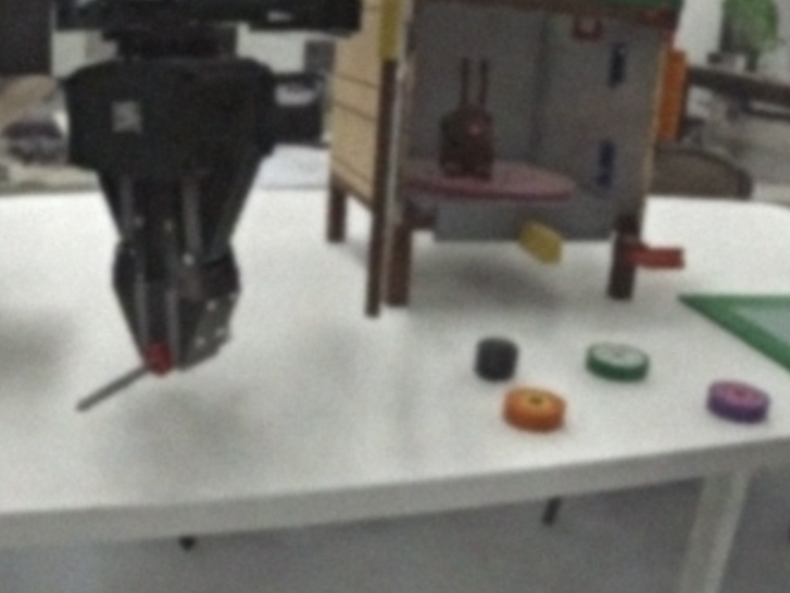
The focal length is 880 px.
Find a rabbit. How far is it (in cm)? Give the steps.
Pixel: (462, 127)
Edges: (465, 57), (465, 175)
Apparent size = 175 − 57 = 118 px
Real size ≈ 8.4 cm
Distance = focal length × real size ÷ apparent size = 880 × 8.4 ÷ 118 = 62.6 cm
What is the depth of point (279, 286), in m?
0.58
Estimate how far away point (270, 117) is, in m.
0.36
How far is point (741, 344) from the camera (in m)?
0.56
